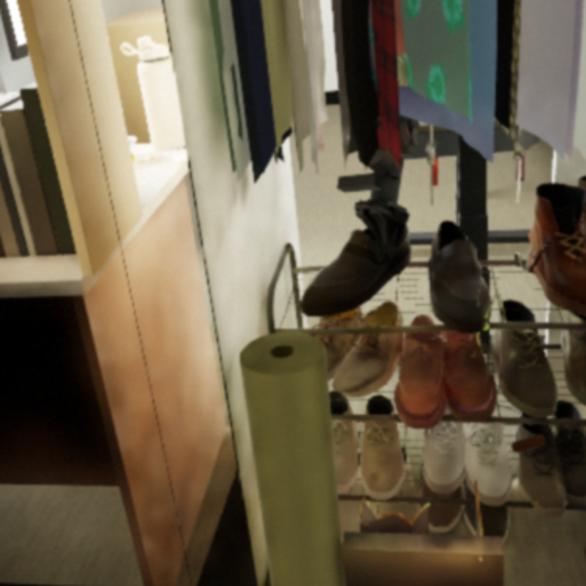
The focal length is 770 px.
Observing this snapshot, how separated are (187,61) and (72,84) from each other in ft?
0.67

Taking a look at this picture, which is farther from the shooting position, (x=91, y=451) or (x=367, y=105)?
(x=91, y=451)

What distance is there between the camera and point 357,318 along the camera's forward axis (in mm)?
1738

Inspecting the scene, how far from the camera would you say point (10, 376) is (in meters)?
1.33

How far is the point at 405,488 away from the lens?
175.0 centimetres

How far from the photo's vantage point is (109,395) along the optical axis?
1.31 metres

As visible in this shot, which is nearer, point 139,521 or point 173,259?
point 139,521

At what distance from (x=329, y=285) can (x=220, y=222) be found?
1.169ft

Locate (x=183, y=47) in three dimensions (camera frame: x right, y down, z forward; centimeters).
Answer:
(-15.1, -33.8, 104.3)

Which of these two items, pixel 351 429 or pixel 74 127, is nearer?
pixel 74 127

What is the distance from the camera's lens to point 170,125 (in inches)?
71.12

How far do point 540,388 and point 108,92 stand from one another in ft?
3.15

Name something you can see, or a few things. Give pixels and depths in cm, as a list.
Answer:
- rolled mat (295,360): 122.1 cm
- dark loafer (371,261): 154.6 cm
- shoe rack (270,293): 147.2 cm
- dark shoe (566,438): 165.7 cm

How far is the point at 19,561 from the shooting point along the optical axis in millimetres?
1727

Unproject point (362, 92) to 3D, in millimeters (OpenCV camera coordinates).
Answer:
(96, -279, 1069)

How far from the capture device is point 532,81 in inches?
46.38

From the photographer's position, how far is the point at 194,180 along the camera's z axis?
42.66 inches

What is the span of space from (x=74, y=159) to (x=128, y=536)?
98.7 centimetres
